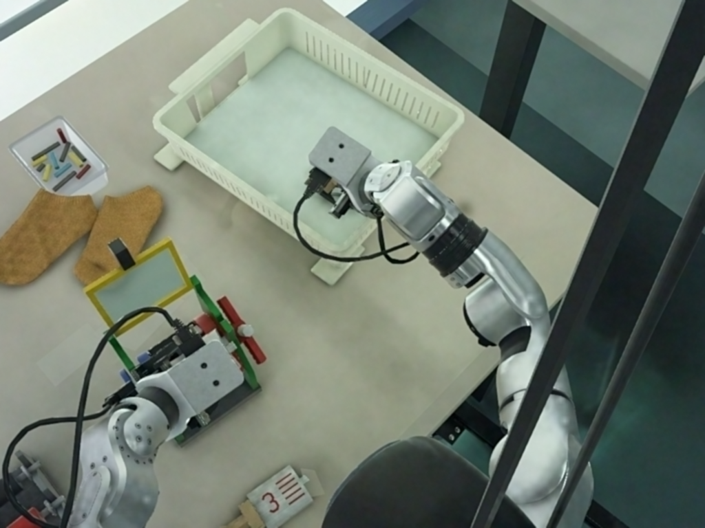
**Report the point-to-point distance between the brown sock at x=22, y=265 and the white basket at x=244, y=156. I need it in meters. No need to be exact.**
0.33 m

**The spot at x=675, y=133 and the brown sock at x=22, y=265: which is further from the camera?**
the spot at x=675, y=133

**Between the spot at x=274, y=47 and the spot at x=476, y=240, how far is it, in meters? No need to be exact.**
0.56 m

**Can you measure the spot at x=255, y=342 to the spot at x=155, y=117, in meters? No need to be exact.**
0.35 m

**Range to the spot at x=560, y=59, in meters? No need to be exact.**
2.27 m

